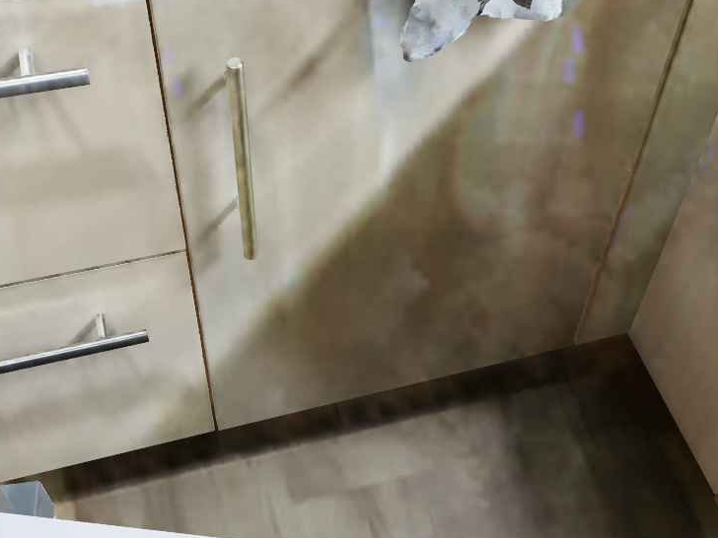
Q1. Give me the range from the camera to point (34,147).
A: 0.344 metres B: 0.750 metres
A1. B

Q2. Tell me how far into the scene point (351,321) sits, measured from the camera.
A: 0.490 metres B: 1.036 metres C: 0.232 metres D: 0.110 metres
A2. B

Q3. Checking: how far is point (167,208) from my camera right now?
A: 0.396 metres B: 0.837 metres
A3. B

